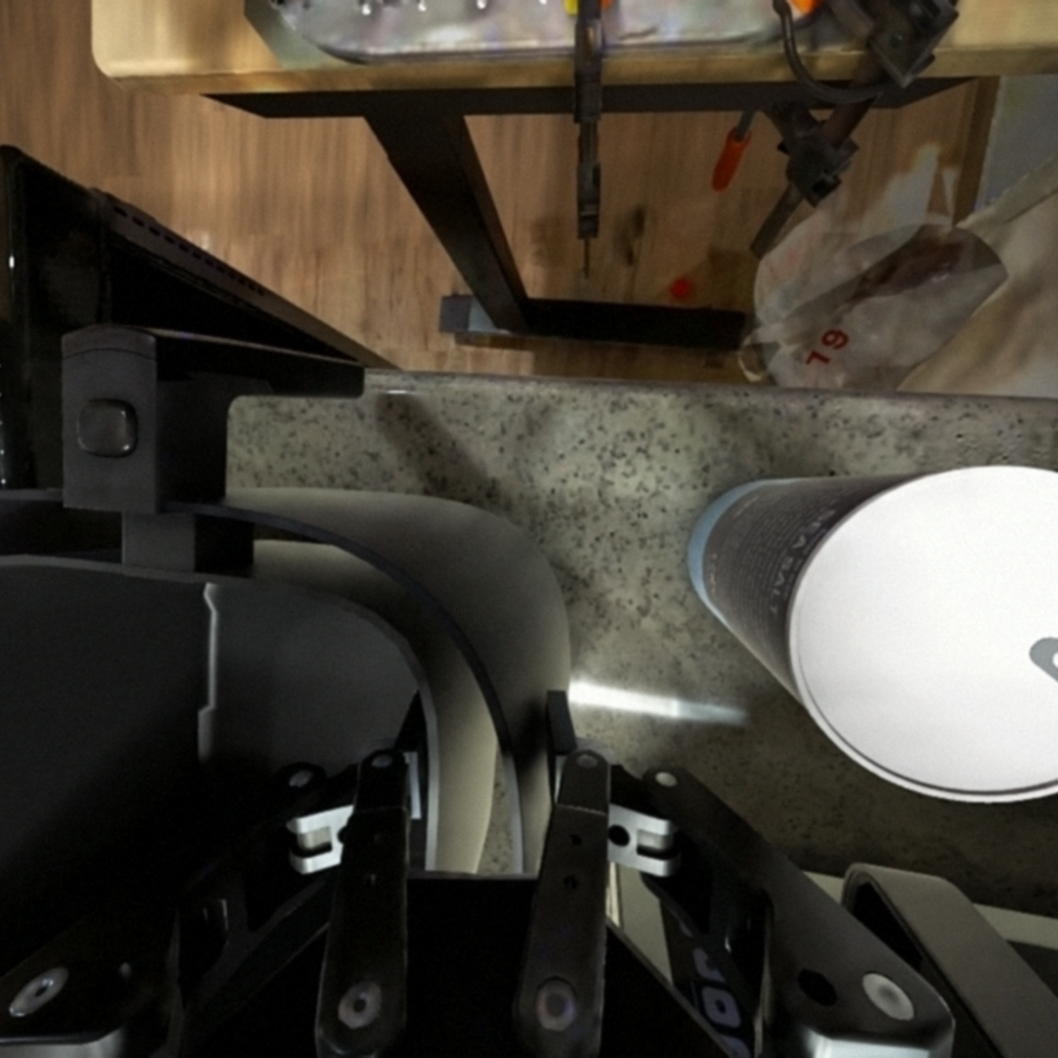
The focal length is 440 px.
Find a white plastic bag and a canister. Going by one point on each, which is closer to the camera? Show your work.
White plastic bag: at (919, 302), depth ≈ 66.7 cm
Canister: at (960, 653), depth ≈ 11.3 cm
Comparison: 11.3 < 66.7
Closer to the camera: canister
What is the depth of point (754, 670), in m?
0.252
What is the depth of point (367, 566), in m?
0.185
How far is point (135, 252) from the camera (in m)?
0.303
